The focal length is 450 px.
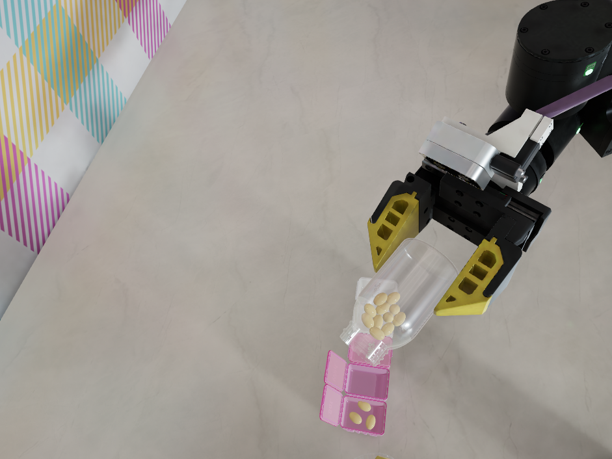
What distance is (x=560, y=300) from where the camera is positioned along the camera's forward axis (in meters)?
0.44

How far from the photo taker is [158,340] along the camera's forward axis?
0.47 metres

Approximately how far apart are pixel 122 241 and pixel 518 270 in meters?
0.45

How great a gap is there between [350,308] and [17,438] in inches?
14.00

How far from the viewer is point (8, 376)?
0.48 m

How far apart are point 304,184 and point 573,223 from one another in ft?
0.98

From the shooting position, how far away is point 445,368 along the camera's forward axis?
421 mm

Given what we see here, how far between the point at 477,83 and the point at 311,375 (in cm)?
43.3

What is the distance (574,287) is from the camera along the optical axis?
44.2 cm

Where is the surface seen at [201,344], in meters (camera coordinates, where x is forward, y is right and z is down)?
(0.466, -0.109, 0.120)

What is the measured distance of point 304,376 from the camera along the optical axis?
43.6 centimetres

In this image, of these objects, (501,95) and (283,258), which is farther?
(501,95)

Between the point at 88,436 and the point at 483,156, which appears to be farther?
the point at 88,436

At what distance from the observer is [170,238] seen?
0.54 metres

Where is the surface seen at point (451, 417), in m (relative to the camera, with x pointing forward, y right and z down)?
(0.400, 0.129, 0.168)

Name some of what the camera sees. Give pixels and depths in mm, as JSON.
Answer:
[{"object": "clear bottle", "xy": [376, 307], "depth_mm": 312}]

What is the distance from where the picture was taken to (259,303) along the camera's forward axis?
480mm

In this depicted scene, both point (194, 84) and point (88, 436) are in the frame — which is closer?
point (88, 436)
